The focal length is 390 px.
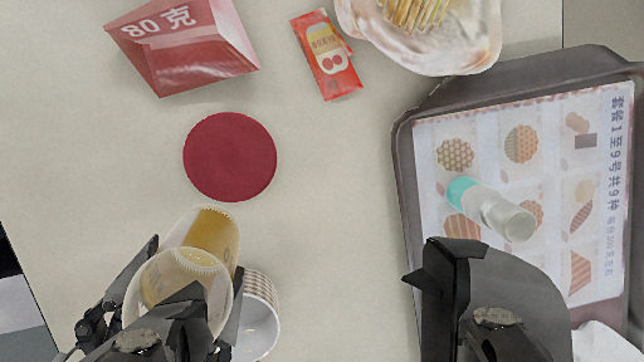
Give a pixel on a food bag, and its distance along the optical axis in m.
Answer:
(466, 48), 0.328 m

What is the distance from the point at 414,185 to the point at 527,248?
162 millimetres

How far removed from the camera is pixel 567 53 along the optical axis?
382 millimetres

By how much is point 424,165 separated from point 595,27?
0.492 m

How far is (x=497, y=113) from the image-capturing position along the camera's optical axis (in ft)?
1.331

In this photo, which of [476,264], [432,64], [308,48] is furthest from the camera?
[308,48]

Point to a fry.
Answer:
(409, 28)

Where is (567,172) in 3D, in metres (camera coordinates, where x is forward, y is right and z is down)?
(0.434, 0.276, -0.009)

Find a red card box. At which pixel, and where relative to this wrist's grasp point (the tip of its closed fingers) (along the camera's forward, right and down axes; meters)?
[205, 53], offset (0.200, -0.094, -0.148)

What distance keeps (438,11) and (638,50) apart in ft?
1.468

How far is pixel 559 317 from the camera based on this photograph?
71 millimetres

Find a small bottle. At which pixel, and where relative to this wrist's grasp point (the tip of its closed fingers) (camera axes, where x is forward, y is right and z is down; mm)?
(476, 209), offset (239, 147, -15)

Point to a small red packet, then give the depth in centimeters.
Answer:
[320,35], 35.7 centimeters

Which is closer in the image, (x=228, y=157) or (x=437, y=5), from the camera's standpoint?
(x=437, y=5)

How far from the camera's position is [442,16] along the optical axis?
34.7 cm

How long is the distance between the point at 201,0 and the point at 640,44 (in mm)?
638

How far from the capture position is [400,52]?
1.125 ft

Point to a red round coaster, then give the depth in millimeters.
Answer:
[233,170], 385 millimeters

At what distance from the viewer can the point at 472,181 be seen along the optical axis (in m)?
0.394

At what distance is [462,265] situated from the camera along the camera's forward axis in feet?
0.264

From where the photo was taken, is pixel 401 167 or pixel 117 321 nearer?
pixel 117 321

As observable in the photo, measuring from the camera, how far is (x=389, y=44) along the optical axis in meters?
0.343

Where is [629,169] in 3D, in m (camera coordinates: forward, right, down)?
(0.443, 0.353, -0.014)
